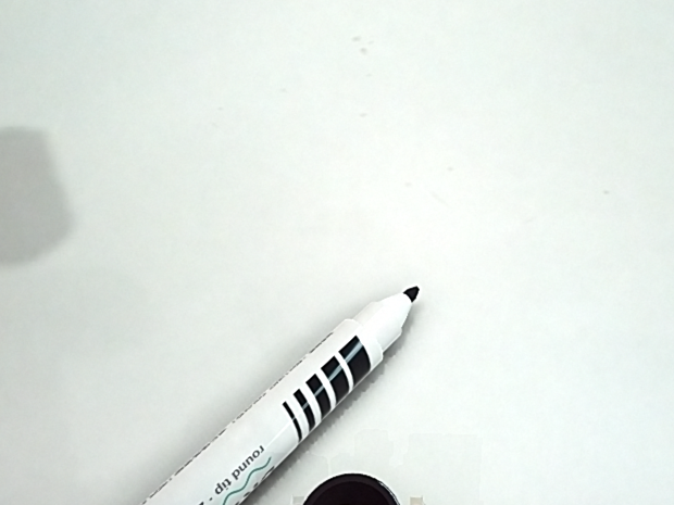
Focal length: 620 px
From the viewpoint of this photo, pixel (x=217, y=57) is 300 mm away.
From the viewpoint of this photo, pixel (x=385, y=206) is 216 mm away.
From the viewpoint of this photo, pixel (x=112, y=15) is 341 mm away.
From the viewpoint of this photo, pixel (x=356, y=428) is 161 mm away.
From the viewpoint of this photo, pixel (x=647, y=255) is 189 mm away.
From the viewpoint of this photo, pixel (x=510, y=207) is 210 mm away.
